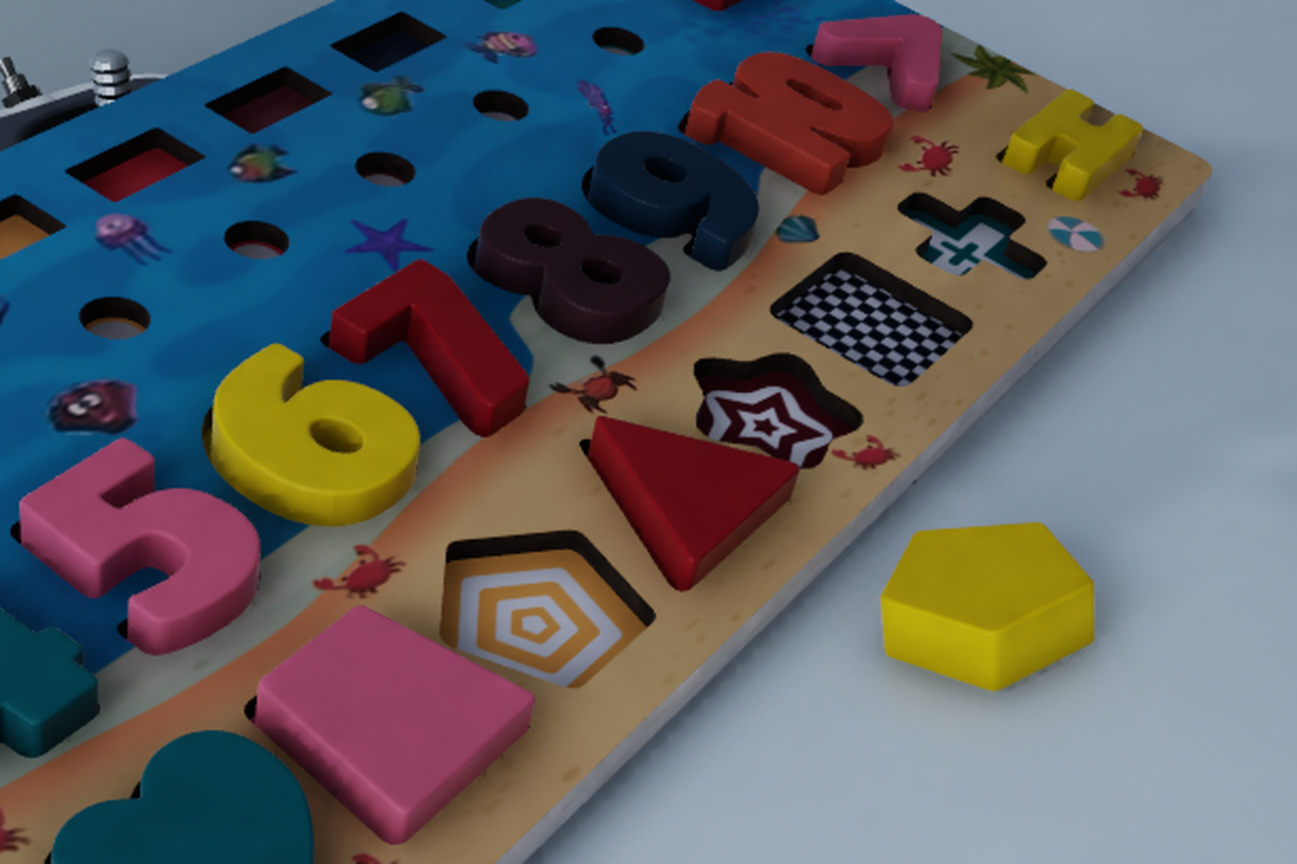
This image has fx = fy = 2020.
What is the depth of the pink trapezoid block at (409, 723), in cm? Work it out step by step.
Actual size ≈ 3.3 cm
Opposite edges: (314, 637), (472, 780)
Size in the image = √((472 − 314)² + (780 − 637)²) = 213 px
Distance = focal length × actual size / size in the image = 2020 × 3.3 / 213 = 31.3 cm
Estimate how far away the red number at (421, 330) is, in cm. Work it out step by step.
Actual size ≈ 3.7 cm
Opposite edges: (360, 295), (528, 392)
Size in the image = √((528 − 360)² + (392 − 295)²) = 194 px
Distance = focal length × actual size / size in the image = 2020 × 3.7 / 194 = 38.5 cm
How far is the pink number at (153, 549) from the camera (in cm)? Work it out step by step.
Actual size ≈ 3.7 cm
Opposite edges: (67, 471), (233, 620)
Size in the image = √((233 − 67)² + (620 − 471)²) = 223 px
Distance = focal length × actual size / size in the image = 2020 × 3.7 / 223 = 33.5 cm
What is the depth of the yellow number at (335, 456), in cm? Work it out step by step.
Actual size ≈ 3.6 cm
Opposite edges: (214, 399), (407, 491)
Size in the image = √((407 − 214)² + (491 − 399)²) = 214 px
Distance = focal length × actual size / size in the image = 2020 × 3.6 / 214 = 34.0 cm
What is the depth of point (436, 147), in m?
0.42
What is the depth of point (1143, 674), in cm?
33.2
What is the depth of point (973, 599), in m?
0.33
